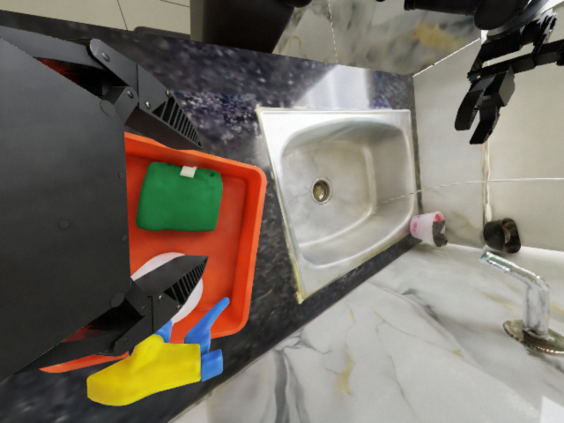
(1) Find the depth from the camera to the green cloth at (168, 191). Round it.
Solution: 24 centimeters
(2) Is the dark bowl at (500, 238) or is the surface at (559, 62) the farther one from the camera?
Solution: The dark bowl at (500, 238)
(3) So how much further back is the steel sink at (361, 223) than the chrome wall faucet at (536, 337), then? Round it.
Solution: 45 centimeters
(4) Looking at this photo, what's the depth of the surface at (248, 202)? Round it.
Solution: 33 centimeters
